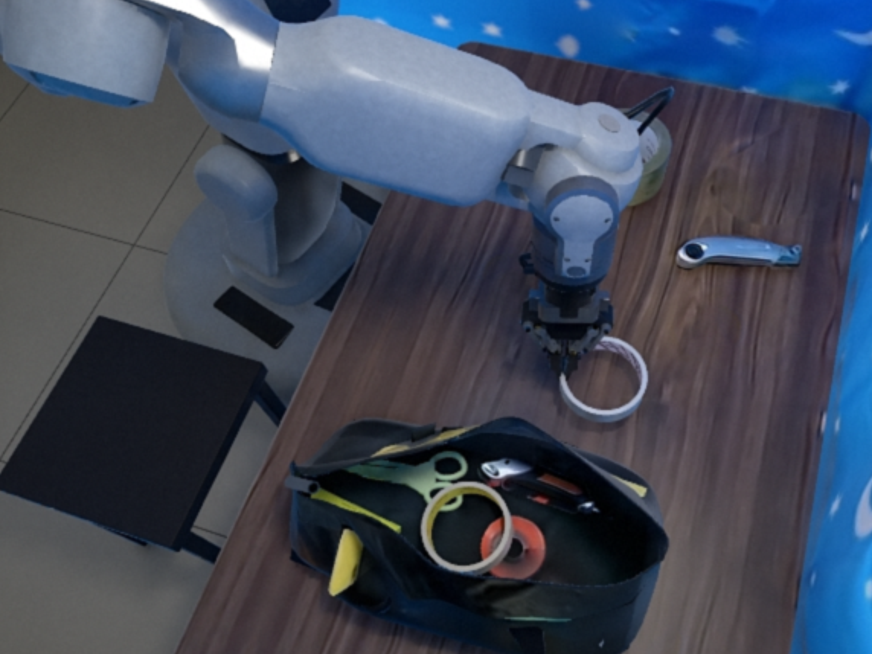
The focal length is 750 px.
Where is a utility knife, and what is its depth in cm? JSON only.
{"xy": [746, 252], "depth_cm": 94.3}
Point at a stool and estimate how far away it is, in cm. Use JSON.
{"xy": [145, 400], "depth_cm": 122.0}
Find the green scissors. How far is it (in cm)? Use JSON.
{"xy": [371, 470], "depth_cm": 84.4}
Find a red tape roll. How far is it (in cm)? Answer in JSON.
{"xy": [534, 560], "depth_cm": 78.2}
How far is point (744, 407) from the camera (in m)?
0.867
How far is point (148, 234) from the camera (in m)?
1.935
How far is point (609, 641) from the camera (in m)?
0.678
